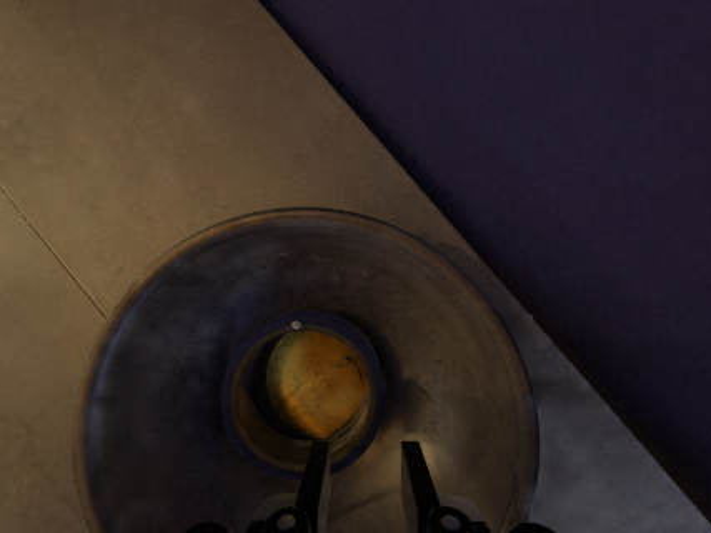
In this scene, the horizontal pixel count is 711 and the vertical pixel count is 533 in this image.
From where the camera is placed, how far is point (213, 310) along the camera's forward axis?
0.17 meters

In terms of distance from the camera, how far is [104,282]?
0.21 meters

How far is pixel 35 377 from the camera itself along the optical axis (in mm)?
210

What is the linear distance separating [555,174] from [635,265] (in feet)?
0.15

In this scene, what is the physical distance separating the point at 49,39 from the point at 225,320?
239 millimetres

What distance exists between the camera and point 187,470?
0.548 ft

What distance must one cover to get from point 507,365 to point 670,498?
0.19 meters

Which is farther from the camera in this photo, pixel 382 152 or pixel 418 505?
pixel 382 152

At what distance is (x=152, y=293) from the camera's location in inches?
5.26

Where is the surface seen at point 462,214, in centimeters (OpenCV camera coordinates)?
(7.7, -3.8, 21.2)

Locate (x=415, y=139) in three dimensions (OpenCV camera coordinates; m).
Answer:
(0.038, -0.080, 0.185)

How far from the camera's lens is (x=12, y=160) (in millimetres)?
214

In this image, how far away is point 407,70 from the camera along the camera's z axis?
14.0 centimetres

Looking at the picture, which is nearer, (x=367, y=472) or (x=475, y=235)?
(x=367, y=472)

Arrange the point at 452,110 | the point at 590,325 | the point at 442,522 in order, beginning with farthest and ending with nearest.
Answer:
the point at 590,325 → the point at 452,110 → the point at 442,522

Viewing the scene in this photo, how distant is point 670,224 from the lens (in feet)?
0.29

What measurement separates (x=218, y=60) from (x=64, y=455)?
293 millimetres
